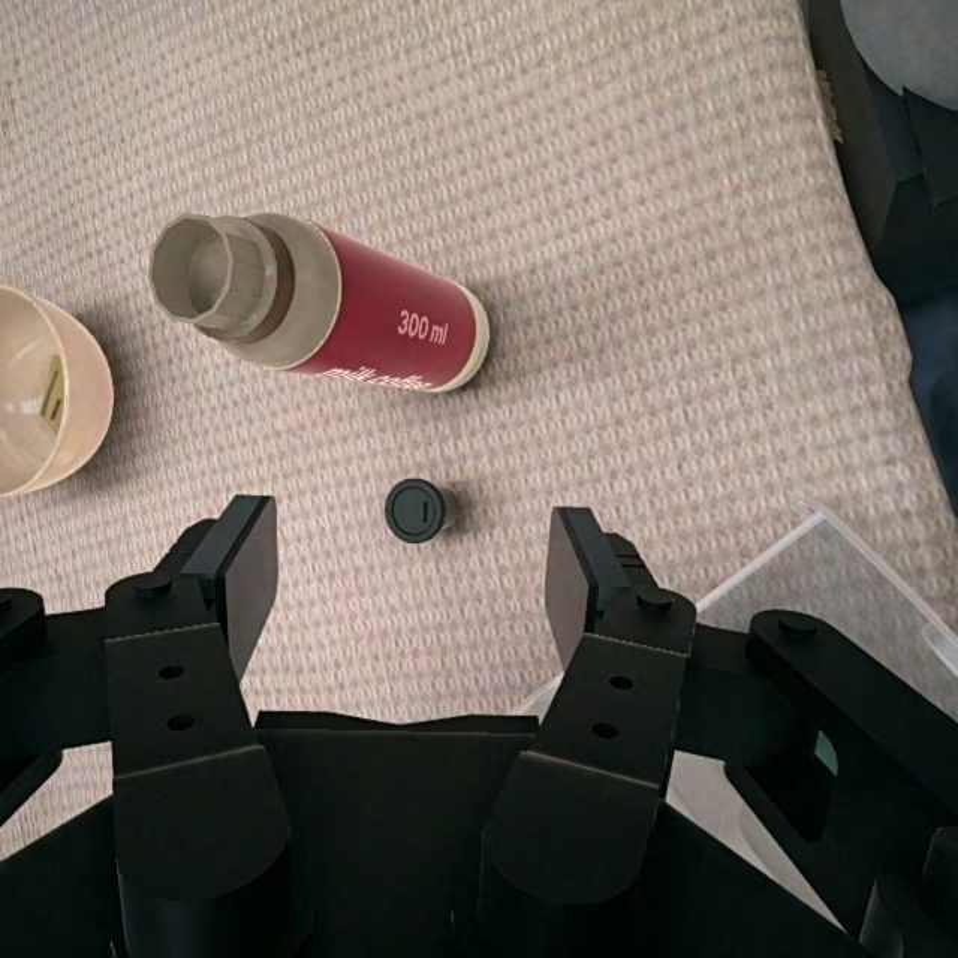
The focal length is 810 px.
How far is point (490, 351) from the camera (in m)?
0.39
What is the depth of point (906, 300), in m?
0.62
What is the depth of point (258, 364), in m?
0.28
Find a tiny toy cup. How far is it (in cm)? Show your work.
Location: (413, 502)
Endpoints: (386, 500), (451, 523)
Size in the image = √((451 − 386)² + (523 − 500)²) = 69 px
True size ≈ 3.4 cm
Distance from the camera = focal length × true size ÷ size in the image = 810 × 3.4 ÷ 69 = 39.9 cm
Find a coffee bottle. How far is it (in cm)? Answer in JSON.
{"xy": [231, 283], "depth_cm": 23.7}
